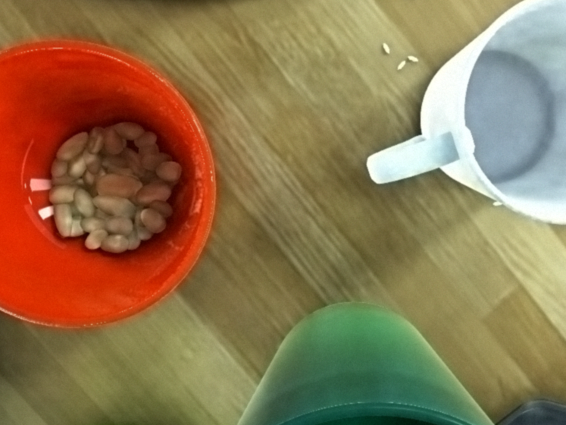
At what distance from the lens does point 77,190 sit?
0.237 m

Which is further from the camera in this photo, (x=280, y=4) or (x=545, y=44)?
(x=280, y=4)

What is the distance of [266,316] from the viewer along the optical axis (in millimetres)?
249

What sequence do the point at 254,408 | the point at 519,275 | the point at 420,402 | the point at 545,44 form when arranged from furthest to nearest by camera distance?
the point at 519,275 → the point at 545,44 → the point at 254,408 → the point at 420,402

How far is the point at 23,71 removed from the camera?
0.650ft

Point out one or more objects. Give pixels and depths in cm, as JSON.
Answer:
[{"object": "legume", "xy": [120, 204], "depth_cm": 23.6}, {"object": "white cup", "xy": [531, 135], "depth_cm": 22.1}]

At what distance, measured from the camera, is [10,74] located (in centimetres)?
19.7

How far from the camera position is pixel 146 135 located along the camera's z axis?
0.762 feet

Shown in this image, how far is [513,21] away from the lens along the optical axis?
159 mm

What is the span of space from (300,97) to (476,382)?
0.167 m

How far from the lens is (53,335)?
0.260 metres

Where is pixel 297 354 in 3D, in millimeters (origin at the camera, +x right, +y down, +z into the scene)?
(4, 36, 129)

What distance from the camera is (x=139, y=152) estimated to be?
0.235m

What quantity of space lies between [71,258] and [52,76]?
80 millimetres

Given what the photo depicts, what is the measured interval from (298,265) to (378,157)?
9.2 cm

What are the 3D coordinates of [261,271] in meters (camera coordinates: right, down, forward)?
(-0.010, 0.028, 0.246)

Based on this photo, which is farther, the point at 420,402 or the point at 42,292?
the point at 42,292

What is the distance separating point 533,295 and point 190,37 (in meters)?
0.207
